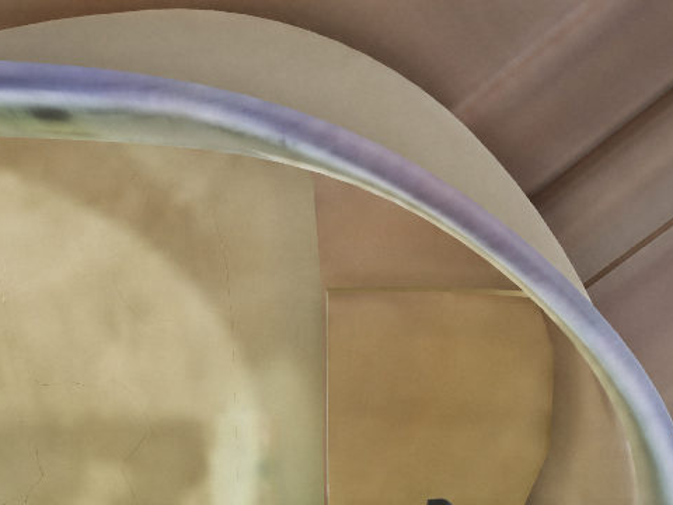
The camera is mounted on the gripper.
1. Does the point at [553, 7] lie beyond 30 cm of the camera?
no
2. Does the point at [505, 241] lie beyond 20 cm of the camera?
no
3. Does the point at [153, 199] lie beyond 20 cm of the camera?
no
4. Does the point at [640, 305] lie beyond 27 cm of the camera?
no
